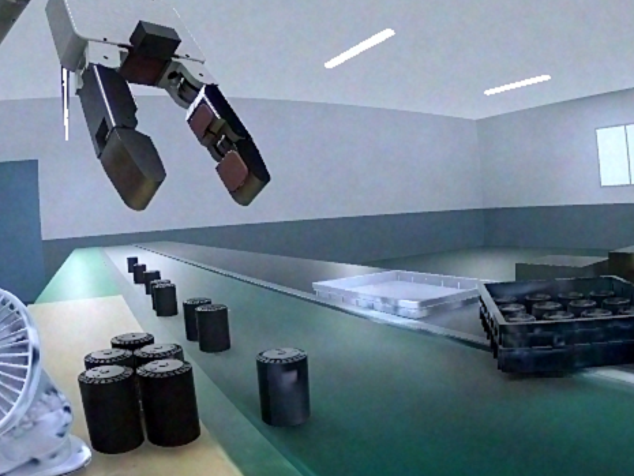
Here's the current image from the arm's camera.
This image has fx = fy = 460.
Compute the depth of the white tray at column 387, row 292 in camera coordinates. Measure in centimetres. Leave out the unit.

124.8

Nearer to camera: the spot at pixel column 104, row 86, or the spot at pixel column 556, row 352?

spot at pixel column 104, row 86

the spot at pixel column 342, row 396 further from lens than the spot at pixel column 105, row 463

yes

